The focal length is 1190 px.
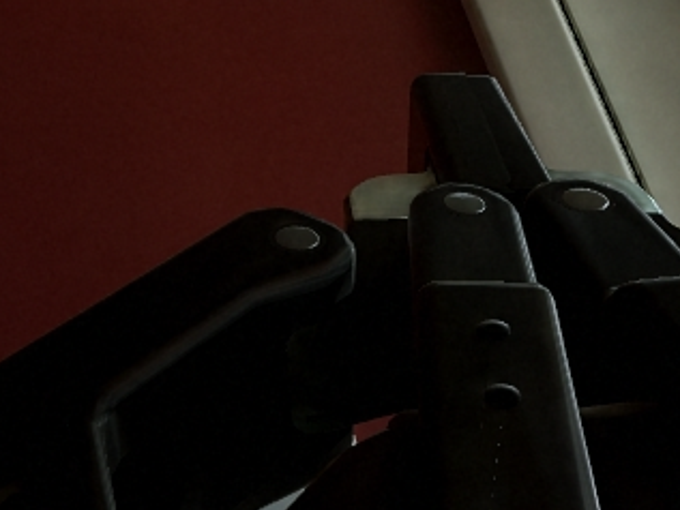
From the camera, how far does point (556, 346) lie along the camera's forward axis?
9.7 centimetres

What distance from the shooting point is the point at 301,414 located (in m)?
0.12

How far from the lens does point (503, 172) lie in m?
0.14

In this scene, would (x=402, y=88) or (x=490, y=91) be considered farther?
(x=402, y=88)

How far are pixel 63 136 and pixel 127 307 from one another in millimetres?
515

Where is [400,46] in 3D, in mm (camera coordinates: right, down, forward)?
(31, -108, 614)

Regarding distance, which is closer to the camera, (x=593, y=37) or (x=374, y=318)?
(x=374, y=318)

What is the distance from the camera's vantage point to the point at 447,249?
11.8 cm

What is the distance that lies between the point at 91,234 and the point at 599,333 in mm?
493

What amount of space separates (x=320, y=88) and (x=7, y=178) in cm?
16.6

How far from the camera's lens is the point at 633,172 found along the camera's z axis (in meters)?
0.58

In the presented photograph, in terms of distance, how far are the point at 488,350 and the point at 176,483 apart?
0.108ft

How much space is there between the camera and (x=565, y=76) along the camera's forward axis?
1.907 feet

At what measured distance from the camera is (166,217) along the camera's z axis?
58.2 cm

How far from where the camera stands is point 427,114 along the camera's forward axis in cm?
15.4

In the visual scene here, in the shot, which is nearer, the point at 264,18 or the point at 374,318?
the point at 374,318

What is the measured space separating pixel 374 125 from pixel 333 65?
42mm

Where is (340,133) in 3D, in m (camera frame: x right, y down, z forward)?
(0.000, -0.060, 0.595)

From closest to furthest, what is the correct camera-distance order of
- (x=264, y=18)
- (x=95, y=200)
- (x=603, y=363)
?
(x=603, y=363)
(x=95, y=200)
(x=264, y=18)

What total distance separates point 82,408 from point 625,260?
0.05 m

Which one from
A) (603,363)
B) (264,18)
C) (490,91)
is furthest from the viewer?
(264,18)

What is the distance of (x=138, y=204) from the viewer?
0.59m

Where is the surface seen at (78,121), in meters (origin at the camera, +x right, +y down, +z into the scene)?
(-0.135, -0.069, 0.608)
